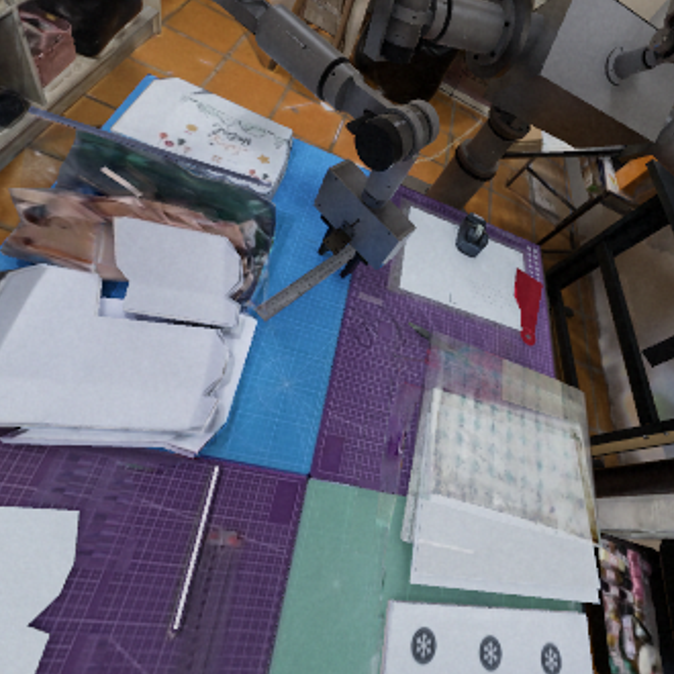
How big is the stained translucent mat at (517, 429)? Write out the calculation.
Physical size ~ 25.8 cm
Edges: (493, 520), (533, 372)
Size in the image = sqrt((533 - 493)**2 + (520 - 372)**2) = 153 px
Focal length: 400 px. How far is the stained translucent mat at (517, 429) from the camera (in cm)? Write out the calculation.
Distance from the camera = focal length * physical size / size in the image = 400 * 25.8 / 153 = 67.5 cm
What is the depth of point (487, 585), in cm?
51.7
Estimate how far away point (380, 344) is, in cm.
66.7
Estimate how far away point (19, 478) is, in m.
0.410
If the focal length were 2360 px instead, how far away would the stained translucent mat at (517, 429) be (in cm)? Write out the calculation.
Distance from the camera = focal length * physical size / size in the image = 2360 * 25.8 / 153 = 398.0 cm
